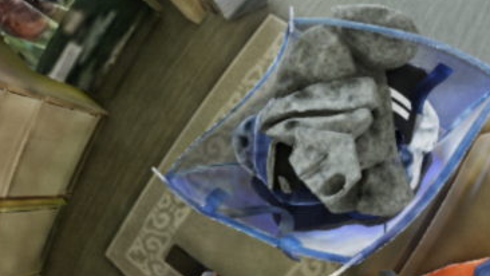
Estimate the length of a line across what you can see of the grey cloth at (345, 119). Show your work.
Physical span ≈ 19.5 cm
Opposite edges: (259, 118), (393, 120)
Apparent span = √((393 - 259)² + (120 - 118)²) = 134 px
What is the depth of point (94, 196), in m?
1.083
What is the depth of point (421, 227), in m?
0.660
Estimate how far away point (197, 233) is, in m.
1.011
